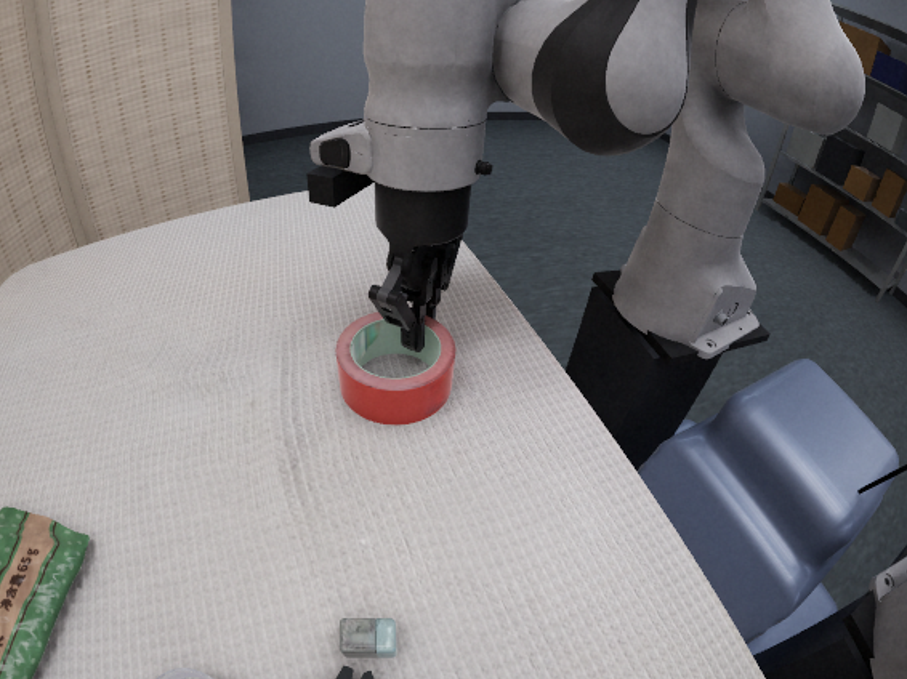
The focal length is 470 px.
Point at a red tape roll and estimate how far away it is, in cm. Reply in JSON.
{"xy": [369, 345], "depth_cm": 45.1}
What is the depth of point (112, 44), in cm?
76.7
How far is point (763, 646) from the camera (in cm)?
58.5
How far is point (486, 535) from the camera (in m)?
0.34
